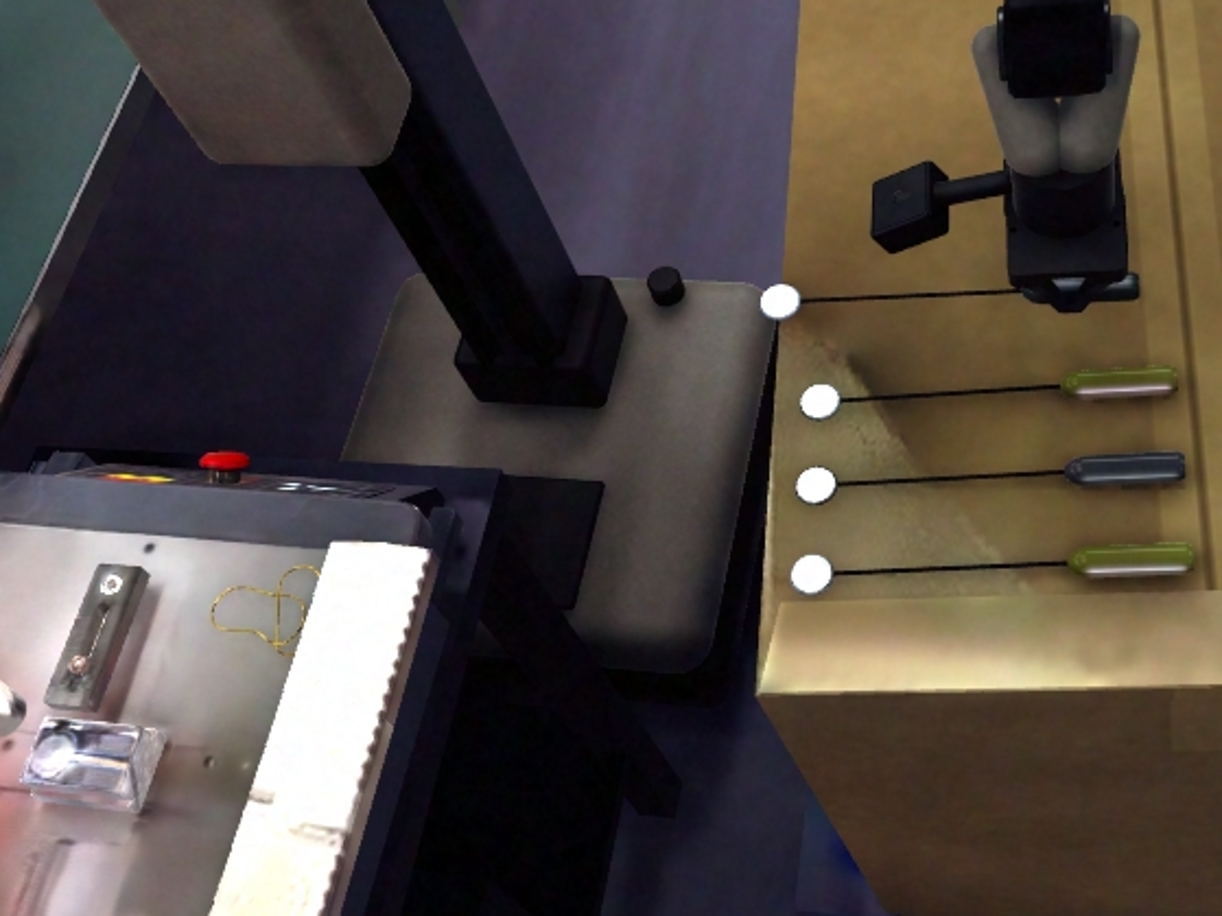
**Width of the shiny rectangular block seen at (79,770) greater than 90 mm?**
no

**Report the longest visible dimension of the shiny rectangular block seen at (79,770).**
78 mm

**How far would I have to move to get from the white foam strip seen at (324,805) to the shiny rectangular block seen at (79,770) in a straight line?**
165 mm

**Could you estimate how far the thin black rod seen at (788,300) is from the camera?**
1039 mm

